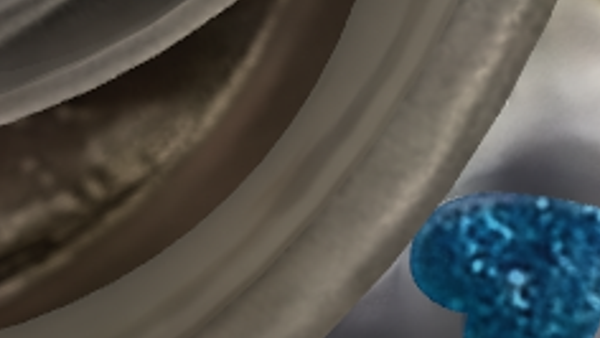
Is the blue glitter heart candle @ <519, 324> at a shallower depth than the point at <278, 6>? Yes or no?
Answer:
No.
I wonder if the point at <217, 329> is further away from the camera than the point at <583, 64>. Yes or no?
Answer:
No.
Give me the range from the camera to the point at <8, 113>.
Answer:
About 8.2 cm.
